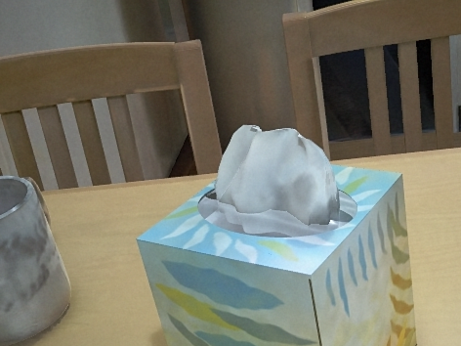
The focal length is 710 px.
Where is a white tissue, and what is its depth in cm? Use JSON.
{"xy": [289, 172], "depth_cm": 37.8}
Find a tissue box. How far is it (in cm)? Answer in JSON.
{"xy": [334, 343], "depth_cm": 36.8}
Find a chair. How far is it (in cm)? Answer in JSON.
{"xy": [29, 77], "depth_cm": 88.4}
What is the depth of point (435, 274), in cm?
54.7
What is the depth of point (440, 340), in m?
0.479
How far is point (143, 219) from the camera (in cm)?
68.8
